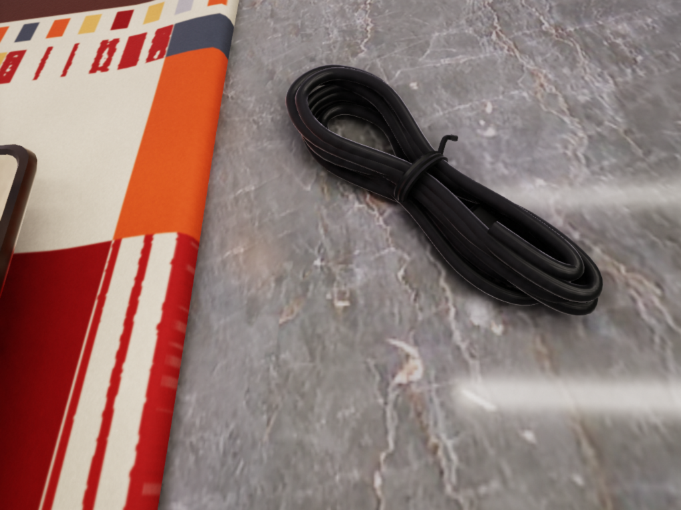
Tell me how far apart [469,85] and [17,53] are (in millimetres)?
198

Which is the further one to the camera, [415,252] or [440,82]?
[440,82]

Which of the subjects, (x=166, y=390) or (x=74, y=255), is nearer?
(x=166, y=390)

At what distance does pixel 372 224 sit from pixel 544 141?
0.063 m

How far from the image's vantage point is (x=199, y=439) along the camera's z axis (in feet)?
0.377

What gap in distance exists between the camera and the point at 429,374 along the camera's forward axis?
116 millimetres

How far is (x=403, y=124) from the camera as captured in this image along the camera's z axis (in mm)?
140

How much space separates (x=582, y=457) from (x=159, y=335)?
109 millimetres

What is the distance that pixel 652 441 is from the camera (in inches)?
4.04

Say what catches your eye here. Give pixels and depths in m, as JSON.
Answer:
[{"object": "black bundled cord", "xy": [440, 199], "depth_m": 0.126}]

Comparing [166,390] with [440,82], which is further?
[440,82]

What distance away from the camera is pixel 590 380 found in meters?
0.110

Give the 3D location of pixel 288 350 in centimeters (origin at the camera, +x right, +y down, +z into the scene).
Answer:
(-1.4, 2.6, 12.3)

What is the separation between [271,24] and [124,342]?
0.477 ft

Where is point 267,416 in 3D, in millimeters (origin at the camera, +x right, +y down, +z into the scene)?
(-19, 41, 116)

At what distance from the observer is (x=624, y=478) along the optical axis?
0.100 m

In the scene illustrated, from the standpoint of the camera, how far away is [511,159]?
0.475ft

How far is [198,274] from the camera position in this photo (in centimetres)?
13.9
